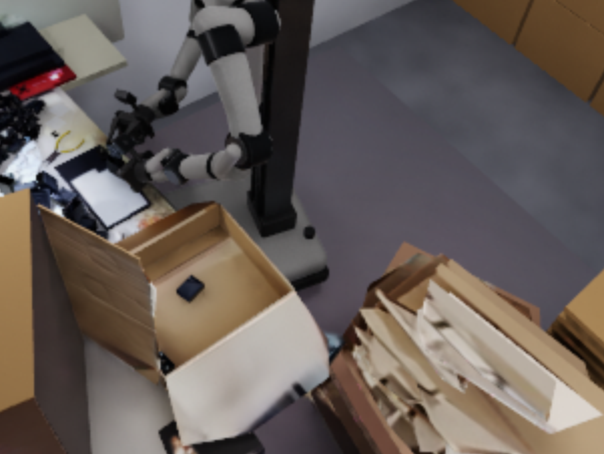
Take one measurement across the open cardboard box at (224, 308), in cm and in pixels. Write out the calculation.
True size ≈ 54.9 cm
Edges: (188, 205), (265, 421)
Size in the image = √((265 - 188)² + (421 - 205)²) = 229 px
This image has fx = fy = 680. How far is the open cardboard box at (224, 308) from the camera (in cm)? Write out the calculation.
Distance = focal length × true size / size in the image = 680 × 54.9 / 229 = 163.0 cm
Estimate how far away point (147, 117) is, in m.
1.807
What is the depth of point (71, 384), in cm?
124.8
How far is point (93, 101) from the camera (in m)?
2.558
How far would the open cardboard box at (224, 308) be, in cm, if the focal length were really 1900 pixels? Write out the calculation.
Distance = focal length × true size / size in the image = 1900 × 54.9 / 229 = 455.5 cm
